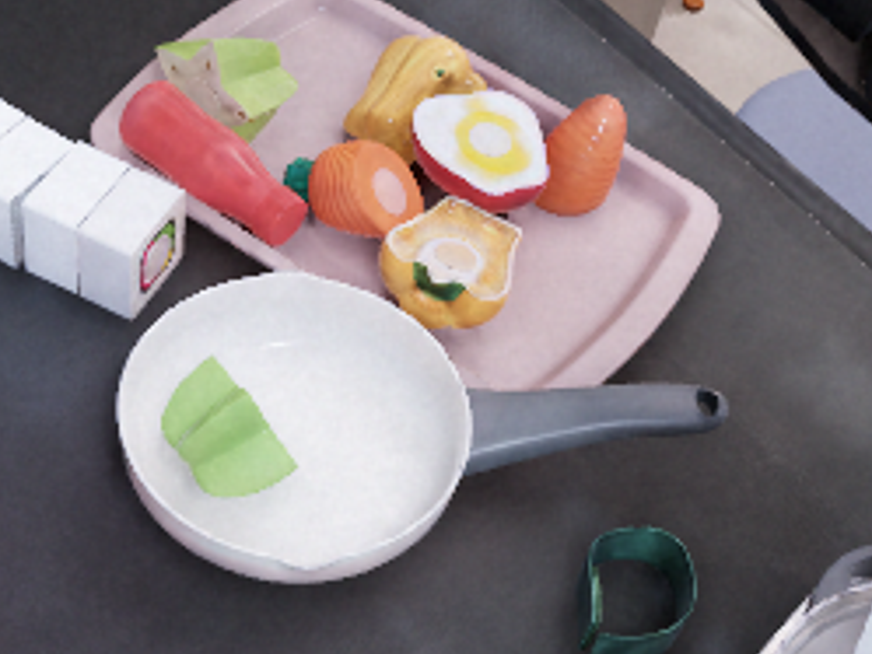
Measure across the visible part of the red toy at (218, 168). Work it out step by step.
True span ≈ 7.8 cm
Edge pixels: (129, 100), (297, 228)
Span in the image = √((297 − 129)² + (228 − 100)²) = 211 px
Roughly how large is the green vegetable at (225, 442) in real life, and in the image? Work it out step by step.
True span ≈ 4.7 cm
Edge pixels: (182, 377), (258, 492)
Span in the image = √((258 − 182)² + (492 − 377)²) = 138 px
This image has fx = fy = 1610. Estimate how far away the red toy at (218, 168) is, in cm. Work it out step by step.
Depth = focal length × true span / span in the image = 1610 × 7.8 / 211 = 59.5 cm
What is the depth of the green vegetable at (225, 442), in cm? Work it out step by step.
Depth = focal length × true span / span in the image = 1610 × 4.7 / 138 = 54.8 cm
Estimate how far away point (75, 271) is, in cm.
57.0
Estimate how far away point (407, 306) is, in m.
0.59
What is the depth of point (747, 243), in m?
0.66
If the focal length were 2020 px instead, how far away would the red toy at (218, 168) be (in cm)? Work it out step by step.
Depth = focal length × true span / span in the image = 2020 × 7.8 / 211 = 74.7 cm
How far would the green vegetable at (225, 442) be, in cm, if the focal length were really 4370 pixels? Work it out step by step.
Depth = focal length × true span / span in the image = 4370 × 4.7 / 138 = 148.8 cm
